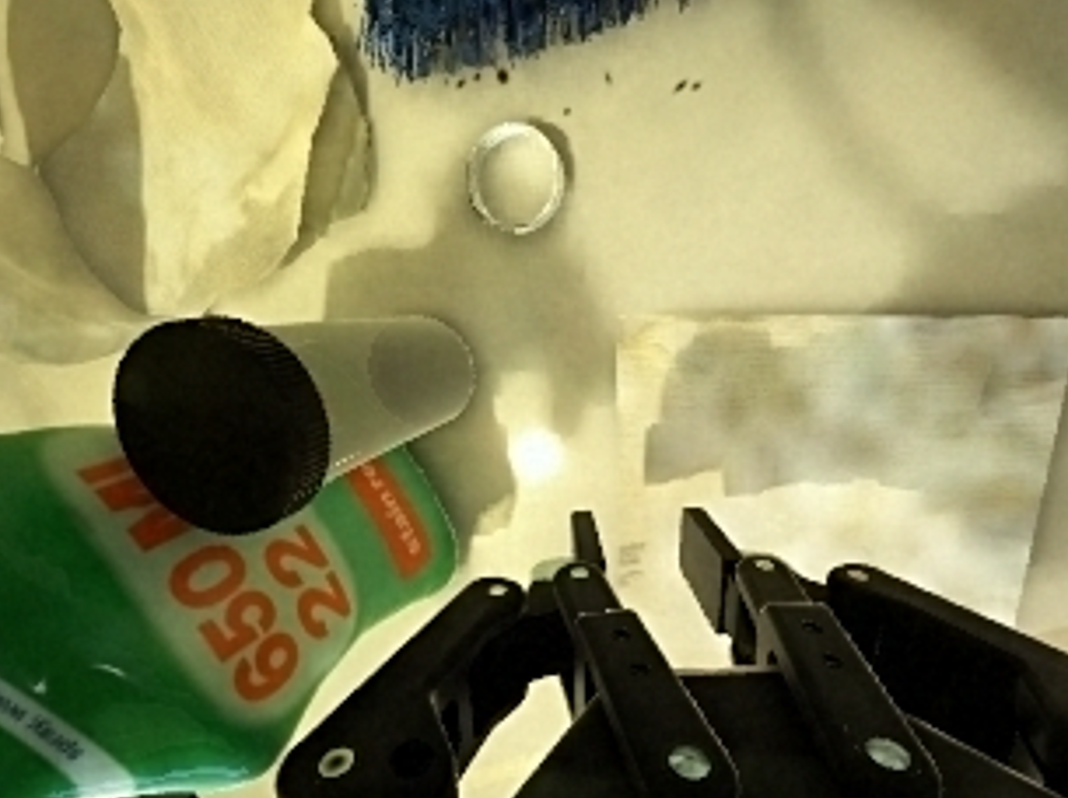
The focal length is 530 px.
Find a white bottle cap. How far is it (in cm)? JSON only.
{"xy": [512, 190], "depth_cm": 19.0}
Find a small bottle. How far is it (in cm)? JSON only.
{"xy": [428, 386], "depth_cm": 17.4}
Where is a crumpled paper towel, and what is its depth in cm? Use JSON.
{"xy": [211, 152], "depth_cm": 21.5}
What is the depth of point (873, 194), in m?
0.166
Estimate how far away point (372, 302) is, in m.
0.218
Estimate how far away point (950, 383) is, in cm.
17.1
